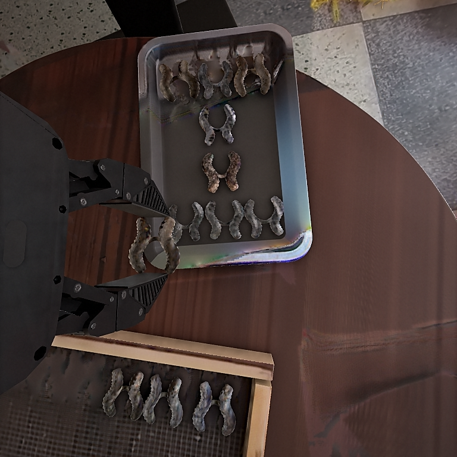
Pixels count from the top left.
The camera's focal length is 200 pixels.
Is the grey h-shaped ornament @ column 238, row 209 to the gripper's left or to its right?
Right!
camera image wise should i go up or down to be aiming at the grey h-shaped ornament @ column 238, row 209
That's a move up.
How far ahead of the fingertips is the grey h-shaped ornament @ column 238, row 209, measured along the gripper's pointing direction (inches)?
Around 2.0 in forward.
